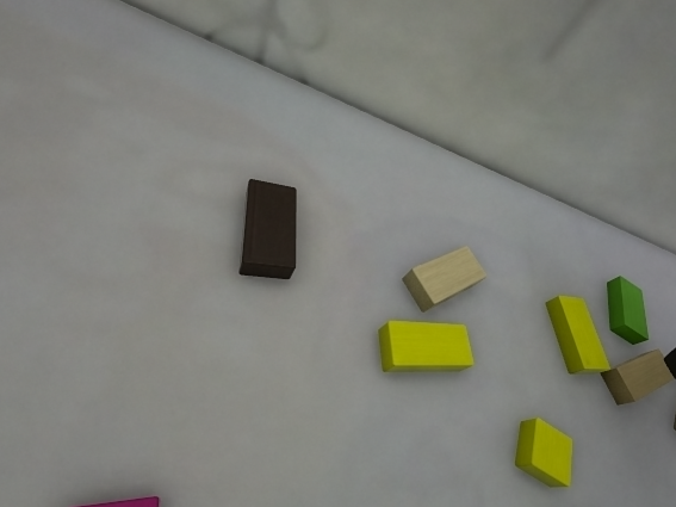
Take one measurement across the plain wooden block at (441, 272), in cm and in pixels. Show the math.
Real span ≈ 2.8 cm
Edge pixels: (434, 259), (454, 295)
Span in pixels = sqrt((454 - 434)^2 + (295 - 259)^2) = 41 px
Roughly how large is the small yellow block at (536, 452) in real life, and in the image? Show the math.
Real span ≈ 3.3 cm
Edge pixels: (516, 451), (572, 454)
Span in pixels = sqrt((572 - 516)^2 + (454 - 451)^2) = 56 px
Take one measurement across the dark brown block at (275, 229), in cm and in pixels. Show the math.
Real span ≈ 2.9 cm
Edge pixels: (243, 227), (296, 231)
Span in pixels = sqrt((296 - 243)^2 + (231 - 227)^2) = 53 px
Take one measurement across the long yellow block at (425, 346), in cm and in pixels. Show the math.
Real span ≈ 2.9 cm
Edge pixels: (425, 322), (425, 372)
Span in pixels = 372 - 322 = 50 px
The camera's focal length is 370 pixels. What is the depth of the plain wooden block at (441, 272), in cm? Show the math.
Depth = focal length * real span / span in pixels = 370 * 2.8 / 41 = 25.3 cm
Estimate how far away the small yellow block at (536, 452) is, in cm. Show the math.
Depth = focal length * real span / span in pixels = 370 * 3.3 / 56 = 21.8 cm
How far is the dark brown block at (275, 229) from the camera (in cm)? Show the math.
Depth = focal length * real span / span in pixels = 370 * 2.9 / 53 = 20.2 cm
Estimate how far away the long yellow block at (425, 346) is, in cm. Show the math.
Depth = focal length * real span / span in pixels = 370 * 2.9 / 50 = 21.5 cm
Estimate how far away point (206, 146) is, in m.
0.234
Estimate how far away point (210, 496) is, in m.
0.152
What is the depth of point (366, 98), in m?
0.315
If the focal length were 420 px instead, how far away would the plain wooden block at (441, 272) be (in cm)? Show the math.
Depth = focal length * real span / span in pixels = 420 * 2.8 / 41 = 28.7 cm
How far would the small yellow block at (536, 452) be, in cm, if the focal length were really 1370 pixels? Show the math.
Depth = focal length * real span / span in pixels = 1370 * 3.3 / 56 = 80.7 cm
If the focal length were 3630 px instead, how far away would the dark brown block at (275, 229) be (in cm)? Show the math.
Depth = focal length * real span / span in pixels = 3630 * 2.9 / 53 = 198.6 cm
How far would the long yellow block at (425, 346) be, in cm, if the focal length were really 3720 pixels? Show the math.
Depth = focal length * real span / span in pixels = 3720 * 2.9 / 50 = 215.8 cm
